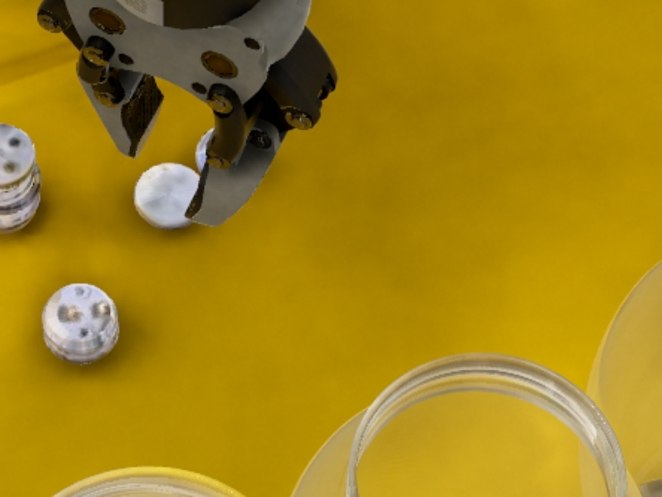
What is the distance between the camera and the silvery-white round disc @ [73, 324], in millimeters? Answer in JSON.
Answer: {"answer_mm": 1107}
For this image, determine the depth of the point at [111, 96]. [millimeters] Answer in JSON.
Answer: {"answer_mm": 1062}
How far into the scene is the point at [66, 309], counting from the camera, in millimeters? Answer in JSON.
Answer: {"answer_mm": 1110}
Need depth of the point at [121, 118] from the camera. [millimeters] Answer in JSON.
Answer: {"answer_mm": 1086}
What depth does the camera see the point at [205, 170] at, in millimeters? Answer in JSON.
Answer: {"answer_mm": 1064}
